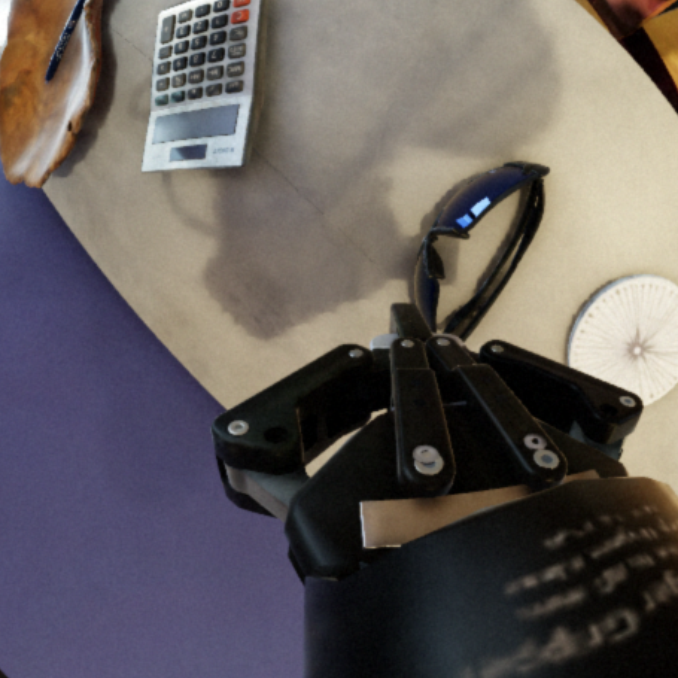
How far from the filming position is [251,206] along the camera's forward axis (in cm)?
26.1

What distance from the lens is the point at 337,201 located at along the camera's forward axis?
0.238 metres

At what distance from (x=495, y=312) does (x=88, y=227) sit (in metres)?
0.403

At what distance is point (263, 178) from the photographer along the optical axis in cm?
24.8

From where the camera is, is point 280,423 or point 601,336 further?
point 601,336

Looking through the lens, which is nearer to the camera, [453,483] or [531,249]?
[453,483]

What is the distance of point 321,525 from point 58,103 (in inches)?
17.68

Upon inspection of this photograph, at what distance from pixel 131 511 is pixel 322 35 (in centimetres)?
38.4

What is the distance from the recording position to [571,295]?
0.211 m

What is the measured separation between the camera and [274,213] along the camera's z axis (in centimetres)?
25.8

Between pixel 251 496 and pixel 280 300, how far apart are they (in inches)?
8.32

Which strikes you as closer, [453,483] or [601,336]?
[453,483]

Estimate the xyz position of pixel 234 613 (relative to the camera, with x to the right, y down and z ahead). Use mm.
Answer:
(-89, 234, 256)

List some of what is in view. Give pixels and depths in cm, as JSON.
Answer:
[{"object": "black sunglasses", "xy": [529, 221], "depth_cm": 19.0}, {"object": "grey calculator", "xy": [200, 72], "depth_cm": 20.6}, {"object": "brown wooden dish", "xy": [29, 149], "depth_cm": 28.3}]

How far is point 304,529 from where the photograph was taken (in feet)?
0.217

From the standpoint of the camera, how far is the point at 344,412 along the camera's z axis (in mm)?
128

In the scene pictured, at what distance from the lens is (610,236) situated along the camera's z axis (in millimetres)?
185

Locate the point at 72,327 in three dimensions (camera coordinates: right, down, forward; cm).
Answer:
(-27.1, -0.7, 31.9)
